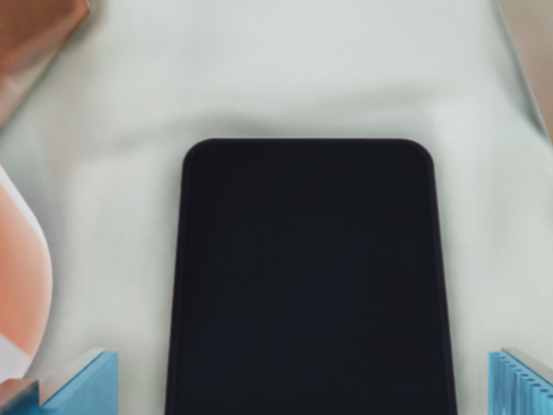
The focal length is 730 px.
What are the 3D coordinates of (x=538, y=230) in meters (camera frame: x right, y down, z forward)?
(0.080, 0.007, 0.220)

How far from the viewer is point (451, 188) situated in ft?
0.744

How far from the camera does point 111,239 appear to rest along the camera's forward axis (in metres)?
0.221

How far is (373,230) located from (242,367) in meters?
0.054

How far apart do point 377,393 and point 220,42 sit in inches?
5.18

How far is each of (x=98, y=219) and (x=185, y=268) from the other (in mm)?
37

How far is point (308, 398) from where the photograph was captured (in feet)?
0.620

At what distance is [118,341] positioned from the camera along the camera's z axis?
207 mm

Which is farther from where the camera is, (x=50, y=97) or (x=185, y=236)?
(x=50, y=97)

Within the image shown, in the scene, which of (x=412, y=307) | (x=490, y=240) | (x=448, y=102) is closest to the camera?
(x=412, y=307)

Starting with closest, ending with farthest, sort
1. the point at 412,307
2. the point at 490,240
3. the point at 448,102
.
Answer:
the point at 412,307, the point at 490,240, the point at 448,102

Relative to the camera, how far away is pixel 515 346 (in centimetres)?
20.5

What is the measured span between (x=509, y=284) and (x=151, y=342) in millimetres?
106

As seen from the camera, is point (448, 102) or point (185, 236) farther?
point (448, 102)

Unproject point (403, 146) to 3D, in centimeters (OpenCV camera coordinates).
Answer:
(3.9, -1.8, 22.1)

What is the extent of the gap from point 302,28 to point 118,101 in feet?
0.225

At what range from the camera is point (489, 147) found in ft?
0.764

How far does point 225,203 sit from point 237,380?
0.052 meters

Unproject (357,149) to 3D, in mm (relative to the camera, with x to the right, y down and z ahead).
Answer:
(25, -18, 220)

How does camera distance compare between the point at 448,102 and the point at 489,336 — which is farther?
the point at 448,102

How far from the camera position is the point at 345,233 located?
20.9cm

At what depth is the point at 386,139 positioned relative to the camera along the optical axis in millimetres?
222

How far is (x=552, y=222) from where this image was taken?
0.728 ft
